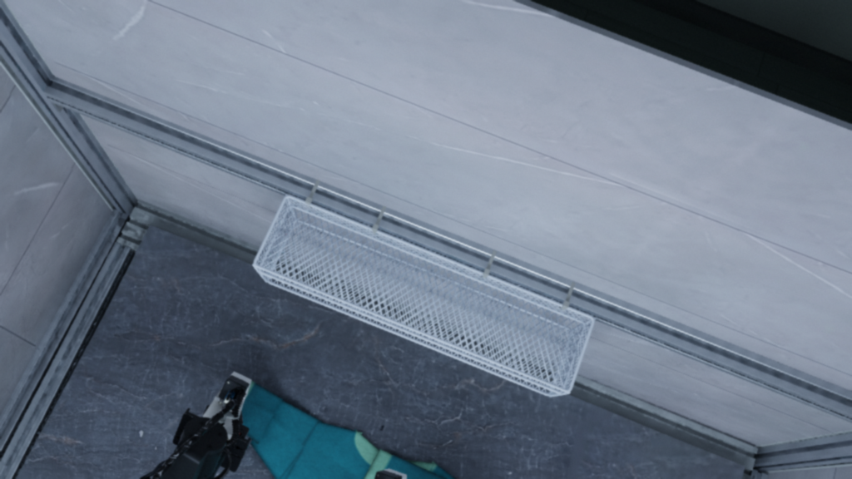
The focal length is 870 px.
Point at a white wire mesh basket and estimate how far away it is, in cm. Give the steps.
Position in the image: (257, 267)
Endpoints: (271, 222), (585, 349)
Size in pixels = √((585 − 271)² + (349 − 222)²) = 339 px
Actual size ≈ 43.7 cm
Distance from the camera = focal length × actual size / size in pixels = 870 × 43.7 / 339 = 112.2 cm
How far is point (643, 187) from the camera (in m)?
0.80
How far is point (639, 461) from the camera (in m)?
1.45
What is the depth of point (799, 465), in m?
1.39
